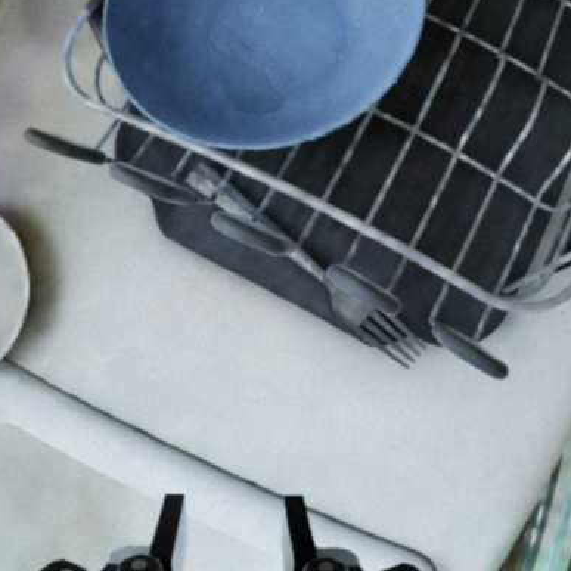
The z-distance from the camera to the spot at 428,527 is 32.9 cm.
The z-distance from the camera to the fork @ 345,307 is 32.1 cm.
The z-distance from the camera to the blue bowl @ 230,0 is 28.0 cm.
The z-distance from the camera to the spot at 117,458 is 33.3 cm.
